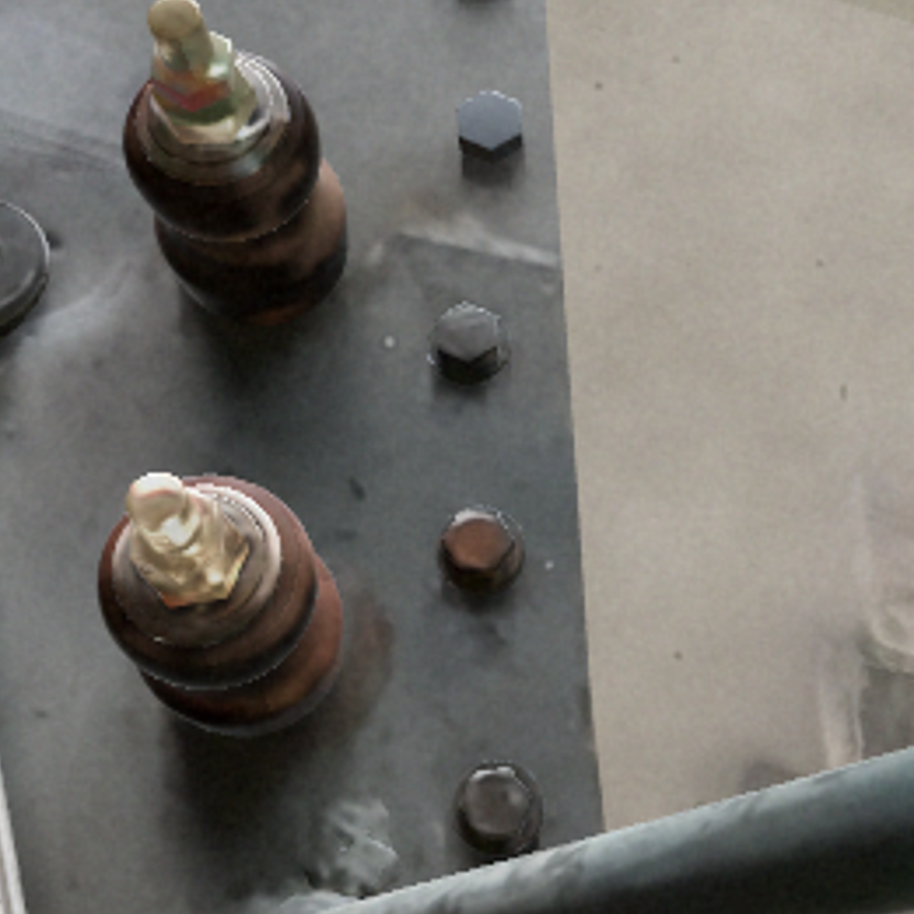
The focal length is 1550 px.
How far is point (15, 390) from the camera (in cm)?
41.8
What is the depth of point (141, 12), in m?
0.46
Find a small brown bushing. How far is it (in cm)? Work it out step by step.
Position in the image: (264, 257)
Endpoints: (140, 194), (318, 121)
Apparent size = sqrt((318 - 140)^2 + (194 - 121)^2) = 192 px
True size: about 4.6 cm
Distance from the camera = focal length * true size / apparent size = 1550 * 4.6 / 192 = 37.1 cm
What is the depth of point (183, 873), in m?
0.38
